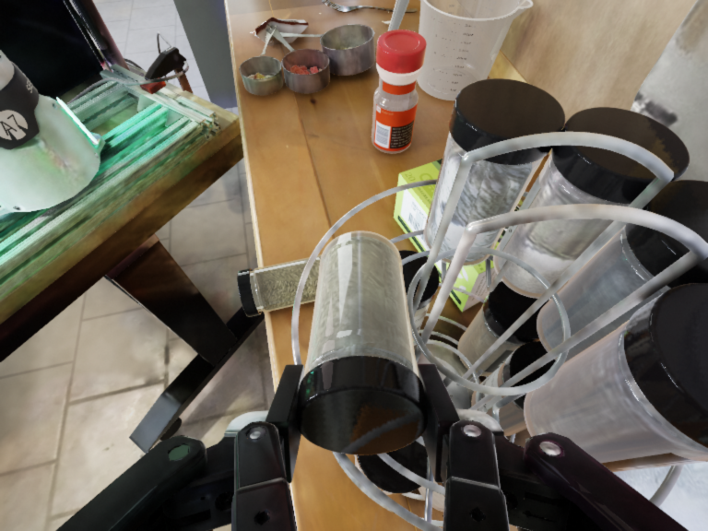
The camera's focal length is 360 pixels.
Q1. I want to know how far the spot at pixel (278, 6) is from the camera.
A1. 694 millimetres

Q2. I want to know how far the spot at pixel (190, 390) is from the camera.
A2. 1038 millimetres

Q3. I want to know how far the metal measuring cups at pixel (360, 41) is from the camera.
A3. 588 millimetres

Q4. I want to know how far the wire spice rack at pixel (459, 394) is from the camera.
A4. 307 millimetres

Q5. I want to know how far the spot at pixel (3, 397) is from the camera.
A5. 1164 millimetres

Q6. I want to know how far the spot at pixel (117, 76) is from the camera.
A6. 684 millimetres

